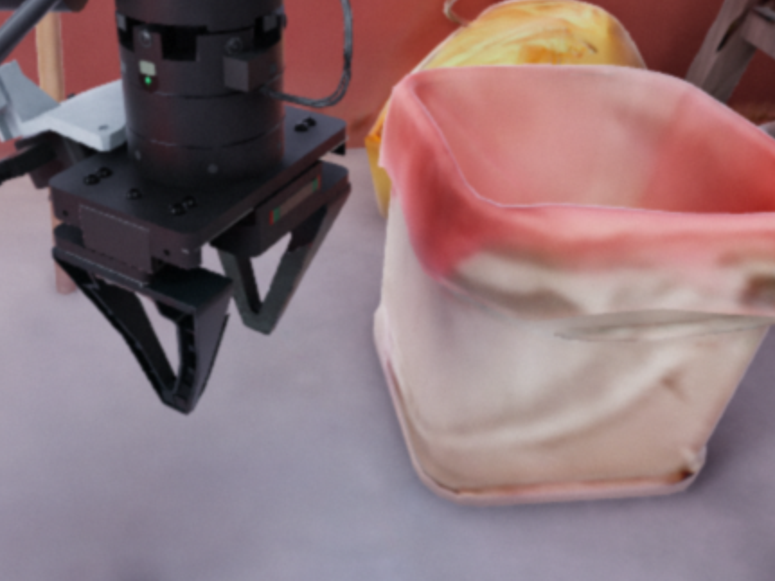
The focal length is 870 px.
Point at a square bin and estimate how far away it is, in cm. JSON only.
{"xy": [650, 200], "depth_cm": 57.8}
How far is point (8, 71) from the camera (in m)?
0.340
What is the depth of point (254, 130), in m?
0.291
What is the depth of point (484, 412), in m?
0.462
